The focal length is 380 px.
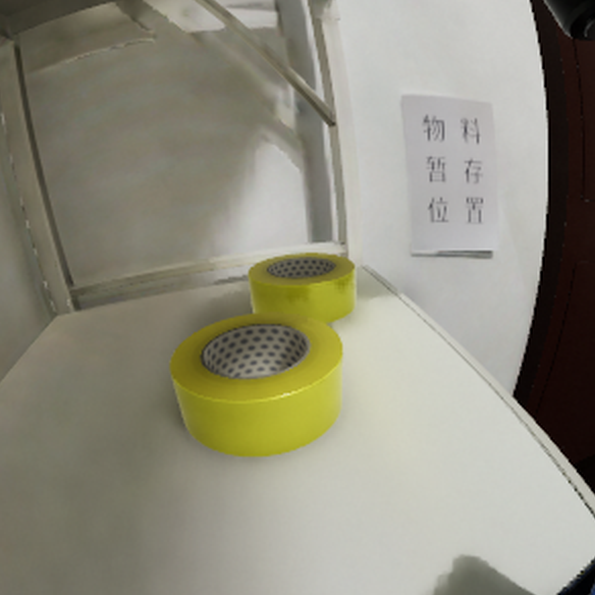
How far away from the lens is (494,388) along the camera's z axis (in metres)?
0.280

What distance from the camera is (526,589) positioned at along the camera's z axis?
0.123 metres

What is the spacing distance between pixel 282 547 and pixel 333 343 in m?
0.145

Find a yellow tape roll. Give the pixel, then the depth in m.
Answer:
(298, 341), 0.292 m

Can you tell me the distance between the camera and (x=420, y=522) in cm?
17.3

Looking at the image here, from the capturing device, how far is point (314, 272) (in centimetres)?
48.4

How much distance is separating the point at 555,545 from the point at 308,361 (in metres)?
0.196

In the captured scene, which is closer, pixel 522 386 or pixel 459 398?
pixel 459 398

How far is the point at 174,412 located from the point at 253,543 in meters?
0.139

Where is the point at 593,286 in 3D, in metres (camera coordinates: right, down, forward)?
(0.899, -0.080, 0.900)

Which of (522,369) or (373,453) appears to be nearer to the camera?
(373,453)

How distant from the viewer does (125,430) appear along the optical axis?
10.01 inches

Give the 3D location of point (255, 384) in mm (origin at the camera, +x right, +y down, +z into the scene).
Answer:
(-26, 53, 226)

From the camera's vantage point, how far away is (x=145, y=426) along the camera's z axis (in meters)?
0.259

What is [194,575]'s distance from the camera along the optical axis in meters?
0.145

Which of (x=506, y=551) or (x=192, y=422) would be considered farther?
(x=192, y=422)

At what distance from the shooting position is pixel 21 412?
0.907ft

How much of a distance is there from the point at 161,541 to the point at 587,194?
114.9cm
